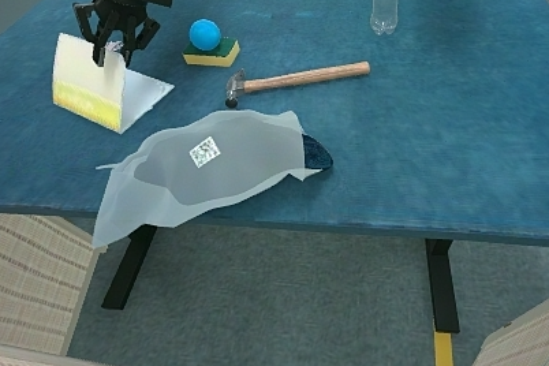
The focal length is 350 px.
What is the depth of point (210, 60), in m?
0.774
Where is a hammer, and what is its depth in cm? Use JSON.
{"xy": [236, 88], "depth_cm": 69.2}
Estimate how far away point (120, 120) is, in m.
0.653
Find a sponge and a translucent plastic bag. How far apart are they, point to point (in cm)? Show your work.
Sponge: at (195, 53), depth ≈ 76.9 cm
Translucent plastic bag: at (224, 141), depth ≈ 53.7 cm
Difference in the image plane ≈ 22.7 cm
Depth difference = 76.9 - 53.7 = 23.2 cm
Distance = sqrt(difference in the image plane^2 + depth difference^2) = sqrt(22.7^2 + 23.2^2) = 32.5 cm
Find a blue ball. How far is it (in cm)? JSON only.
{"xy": [209, 32], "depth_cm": 73.5}
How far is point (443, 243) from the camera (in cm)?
112.3
